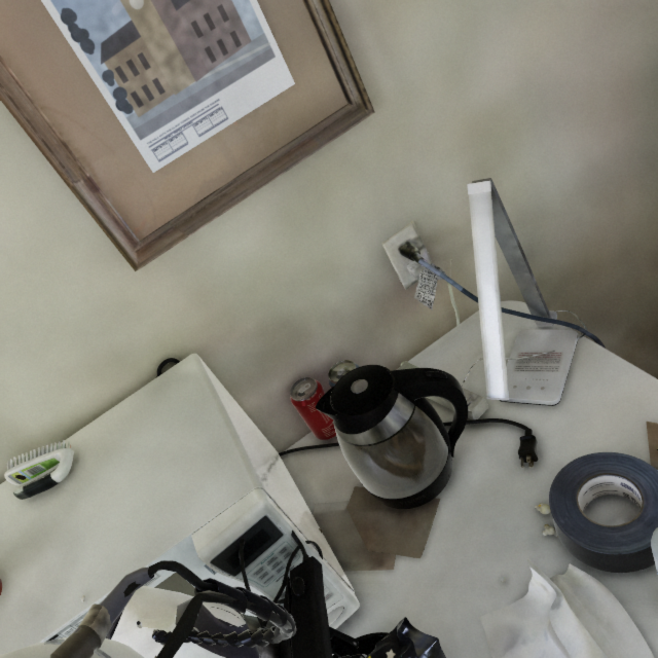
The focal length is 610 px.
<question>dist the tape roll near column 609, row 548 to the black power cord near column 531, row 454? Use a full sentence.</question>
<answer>The estimated distance from the black power cord near column 531, row 454 to the tape roll near column 609, row 548 is 0.202 m.</answer>
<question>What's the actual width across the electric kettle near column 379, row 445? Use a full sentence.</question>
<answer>Width-wise, the electric kettle near column 379, row 445 comes in at 0.207 m.</answer>
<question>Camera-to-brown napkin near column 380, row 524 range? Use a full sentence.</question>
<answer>Relative to the camera, the brown napkin near column 380, row 524 sits at a depth of 0.999 m.</answer>
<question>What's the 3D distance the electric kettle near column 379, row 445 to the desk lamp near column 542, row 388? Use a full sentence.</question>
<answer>Measured point to point, the electric kettle near column 379, row 445 and the desk lamp near column 542, row 388 are 0.327 m apart.</answer>
